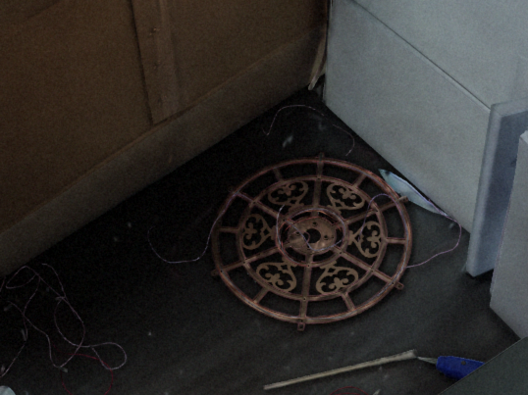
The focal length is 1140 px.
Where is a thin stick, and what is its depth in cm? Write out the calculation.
Location: (330, 372)
Edges: (262, 386), (417, 352)
Size in pixels = √((417 - 262)² + (386 - 352)²) = 159 px
True size ≈ 19.4 cm
Depth = focal length × true size / size in pixels = 1140 × 19.4 / 159 = 139.1 cm
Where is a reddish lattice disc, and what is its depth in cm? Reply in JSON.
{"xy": [326, 245], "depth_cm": 149.6}
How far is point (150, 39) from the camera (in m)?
1.28
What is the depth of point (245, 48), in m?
1.44
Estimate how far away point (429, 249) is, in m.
1.50
